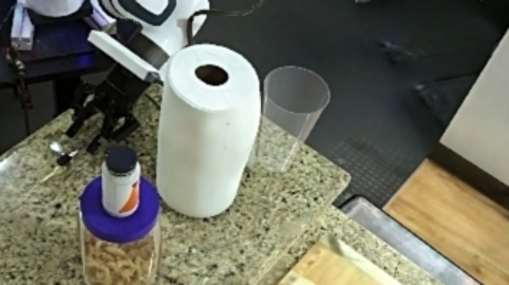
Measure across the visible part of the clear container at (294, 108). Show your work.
Real size: about 18.7 cm
Edge pixels: (289, 167), (299, 67)
Size in the image = sqrt((299 - 289)^2 + (167 - 67)^2) = 100 px
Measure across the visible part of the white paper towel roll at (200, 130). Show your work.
Real size: about 14.9 cm
Edge pixels: (159, 125), (255, 137)
Size in the image = sqrt((255 - 159)^2 + (137 - 125)^2) = 97 px
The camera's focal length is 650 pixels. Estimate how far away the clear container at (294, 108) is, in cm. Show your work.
Distance from the camera = focal length * real size / size in the image = 650 * 18.7 / 100 = 121.5 cm
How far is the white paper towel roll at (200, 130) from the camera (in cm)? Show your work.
Distance from the camera = focal length * real size / size in the image = 650 * 14.9 / 97 = 99.8 cm
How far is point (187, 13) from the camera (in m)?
1.153
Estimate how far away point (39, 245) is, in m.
1.080
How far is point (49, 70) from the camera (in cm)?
162.7
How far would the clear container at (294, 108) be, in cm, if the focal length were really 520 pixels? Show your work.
Distance from the camera = focal length * real size / size in the image = 520 * 18.7 / 100 = 97.2 cm
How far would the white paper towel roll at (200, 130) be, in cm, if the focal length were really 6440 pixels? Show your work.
Distance from the camera = focal length * real size / size in the image = 6440 * 14.9 / 97 = 989.2 cm
